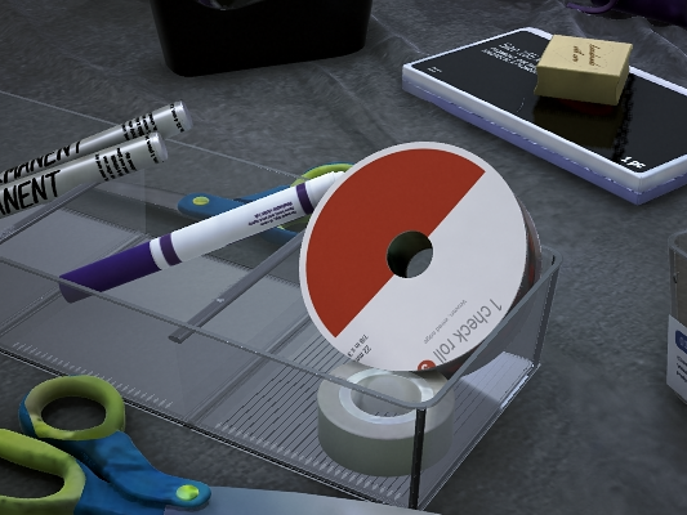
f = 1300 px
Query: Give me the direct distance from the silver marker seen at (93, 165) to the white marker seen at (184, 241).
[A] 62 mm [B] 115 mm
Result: A
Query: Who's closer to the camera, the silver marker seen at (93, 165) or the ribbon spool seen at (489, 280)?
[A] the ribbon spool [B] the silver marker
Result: A
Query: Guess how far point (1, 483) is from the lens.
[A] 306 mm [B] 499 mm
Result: B
